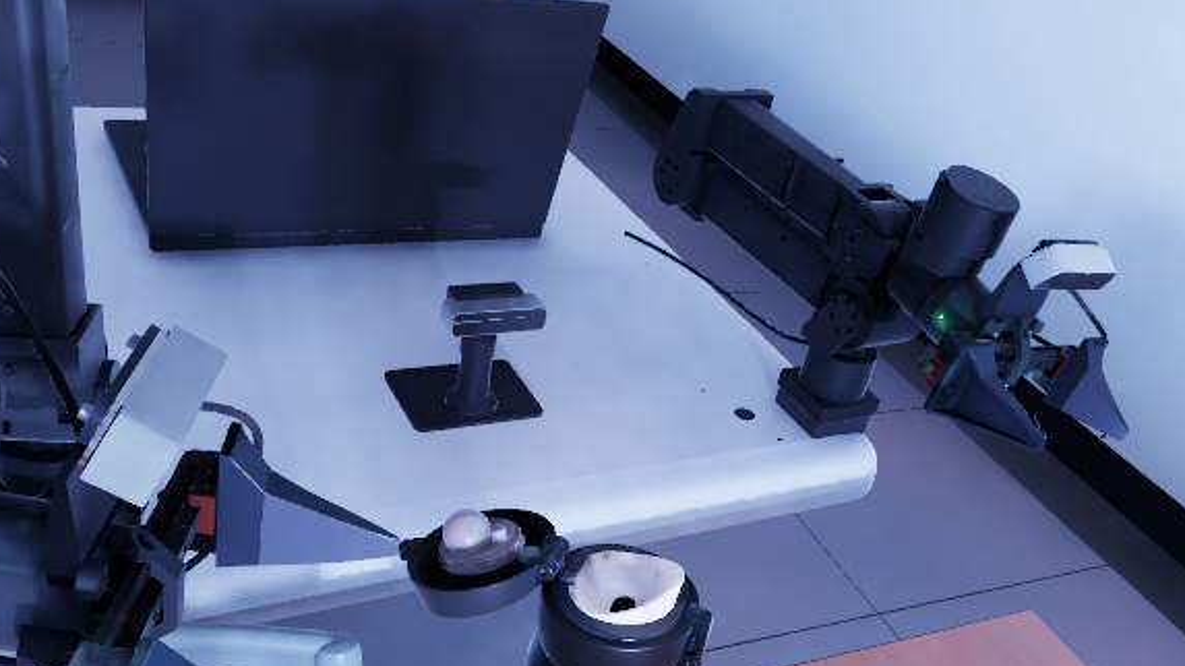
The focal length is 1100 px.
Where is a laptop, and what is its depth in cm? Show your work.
Position in the image: (383, 156)
Edges: (144, 116), (576, 116)
Span in pixels = 576 - 144 = 432 px
True span ≈ 37.6 cm
Depth = focal length × true span / span in pixels = 1100 × 37.6 / 432 = 95.7 cm
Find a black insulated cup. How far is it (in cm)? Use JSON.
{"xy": [588, 644], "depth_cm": 41.3}
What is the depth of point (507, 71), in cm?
99.0
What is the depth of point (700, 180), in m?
1.05
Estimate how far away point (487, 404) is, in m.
0.89
